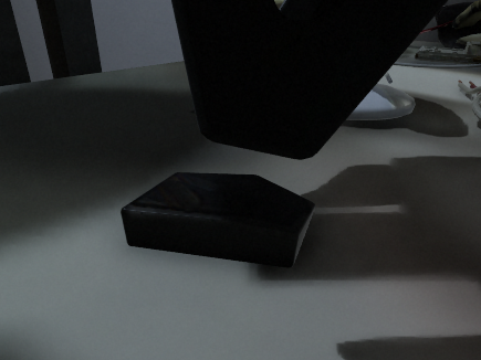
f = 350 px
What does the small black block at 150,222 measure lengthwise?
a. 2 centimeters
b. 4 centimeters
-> b.
